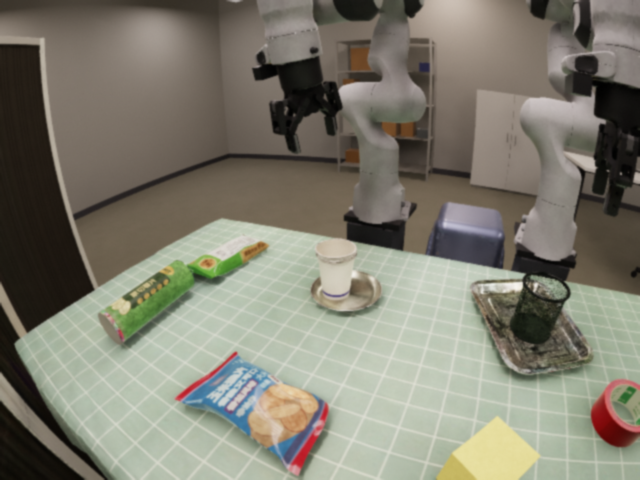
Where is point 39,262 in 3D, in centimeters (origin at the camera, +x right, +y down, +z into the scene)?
(-103.2, 8.3, 86.6)

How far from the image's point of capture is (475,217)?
0.868m

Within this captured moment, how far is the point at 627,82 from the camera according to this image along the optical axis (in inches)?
8.47

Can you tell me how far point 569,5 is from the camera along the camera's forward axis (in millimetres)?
376

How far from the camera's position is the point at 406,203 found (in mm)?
1012

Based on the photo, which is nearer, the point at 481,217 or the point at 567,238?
the point at 567,238

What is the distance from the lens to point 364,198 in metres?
0.893

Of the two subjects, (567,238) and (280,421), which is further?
(567,238)

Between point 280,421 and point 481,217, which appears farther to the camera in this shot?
point 481,217

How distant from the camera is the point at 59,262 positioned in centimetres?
98.6

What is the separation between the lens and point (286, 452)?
0.306 meters

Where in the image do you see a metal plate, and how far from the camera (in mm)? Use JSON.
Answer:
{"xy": [370, 288], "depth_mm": 629}

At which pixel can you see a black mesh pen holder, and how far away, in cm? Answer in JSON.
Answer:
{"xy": [534, 335], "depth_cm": 44.0}

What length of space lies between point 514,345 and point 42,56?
1.671 meters

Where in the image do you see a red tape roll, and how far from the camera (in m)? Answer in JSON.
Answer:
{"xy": [627, 394], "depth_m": 0.281}

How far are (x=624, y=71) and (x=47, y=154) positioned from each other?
5.158 ft

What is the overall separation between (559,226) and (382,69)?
60.2cm

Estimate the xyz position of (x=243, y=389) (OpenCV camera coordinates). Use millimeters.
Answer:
(-96, 188, 368)

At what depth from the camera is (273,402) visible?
0.358m

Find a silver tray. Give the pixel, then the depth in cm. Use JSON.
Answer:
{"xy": [526, 357], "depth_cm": 42.2}

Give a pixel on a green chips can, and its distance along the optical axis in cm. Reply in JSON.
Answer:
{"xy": [138, 301], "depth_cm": 50.4}

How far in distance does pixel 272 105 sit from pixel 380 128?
447mm

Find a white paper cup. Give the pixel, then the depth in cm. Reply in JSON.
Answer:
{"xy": [336, 287], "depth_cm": 58.0}
